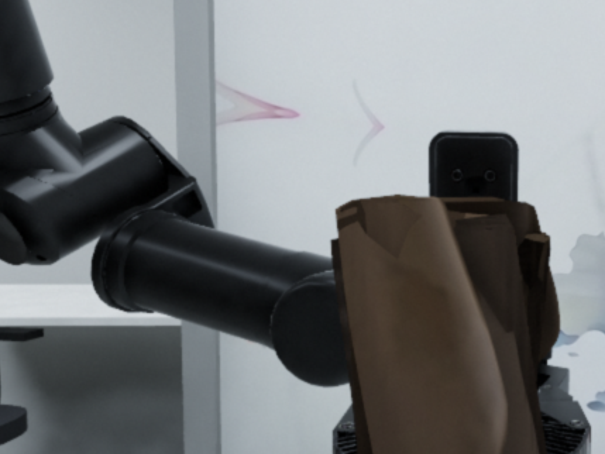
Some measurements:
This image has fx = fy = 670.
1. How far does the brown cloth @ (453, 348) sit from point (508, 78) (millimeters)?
763
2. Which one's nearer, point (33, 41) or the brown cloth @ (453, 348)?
brown cloth @ (453, 348)
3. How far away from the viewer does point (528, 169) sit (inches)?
32.3
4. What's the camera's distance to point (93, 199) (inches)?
22.8
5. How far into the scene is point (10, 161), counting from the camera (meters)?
0.568
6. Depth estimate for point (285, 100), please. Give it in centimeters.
90.9
